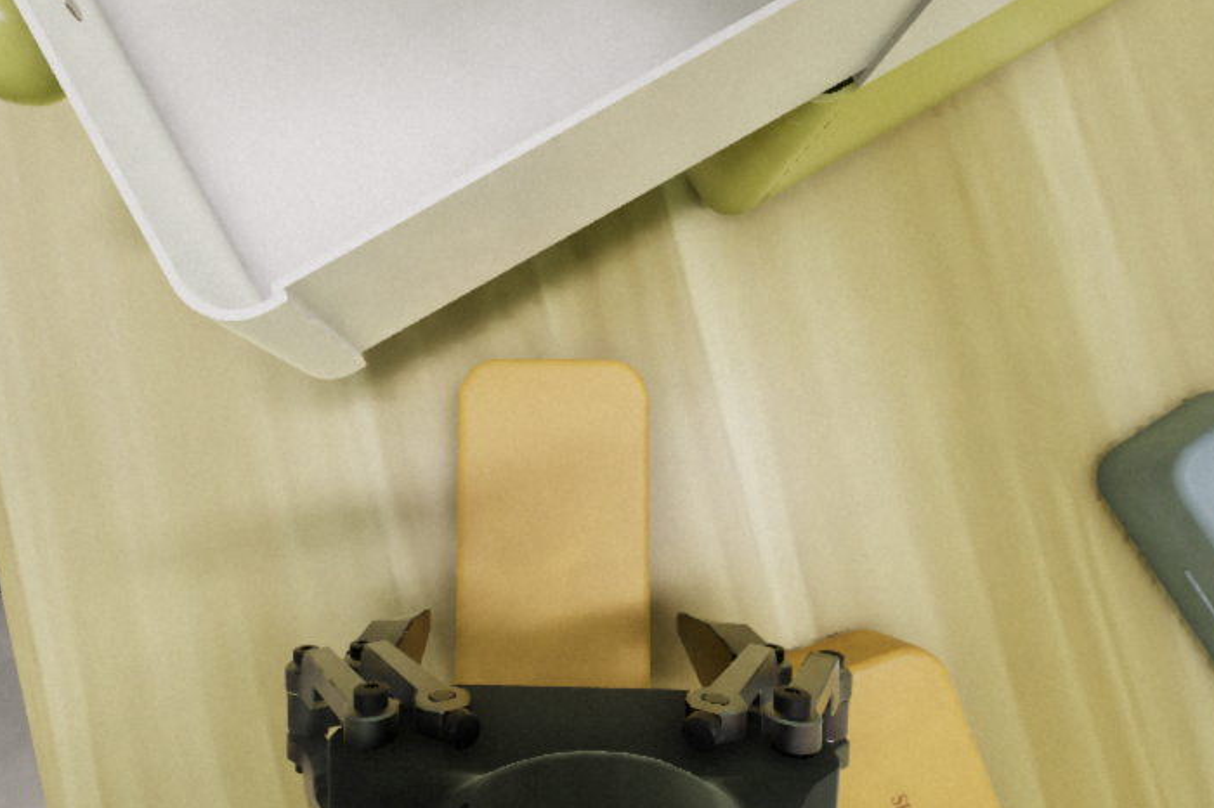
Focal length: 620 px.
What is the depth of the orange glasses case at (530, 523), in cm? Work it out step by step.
Real span ≈ 6.5 cm
Edges: (458, 523), (648, 523)
Apparent span = 648 - 458 = 190 px
Depth = focal length · real span / apparent span = 620 · 6.5 / 190 = 21.2 cm
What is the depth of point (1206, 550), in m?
0.216
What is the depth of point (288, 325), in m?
0.127
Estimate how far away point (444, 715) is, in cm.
11.1
